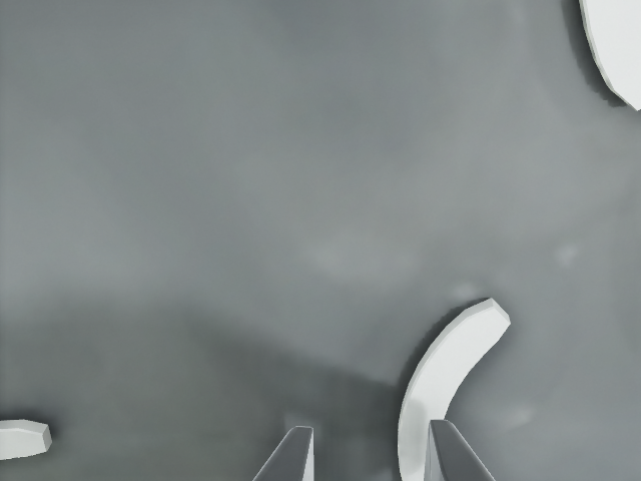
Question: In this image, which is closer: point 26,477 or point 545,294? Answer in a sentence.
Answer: From the camera's viewpoint, the closer of point 26,477 and point 545,294 is point 545,294.

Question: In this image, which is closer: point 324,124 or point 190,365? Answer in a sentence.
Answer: From the camera's viewpoint, the closer of point 324,124 and point 190,365 is point 324,124.

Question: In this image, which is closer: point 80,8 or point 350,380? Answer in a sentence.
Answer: From the camera's viewpoint, the closer of point 80,8 and point 350,380 is point 80,8.

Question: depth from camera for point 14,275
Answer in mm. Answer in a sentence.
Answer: Point 14,275 appears at a camera distance of 111 mm.

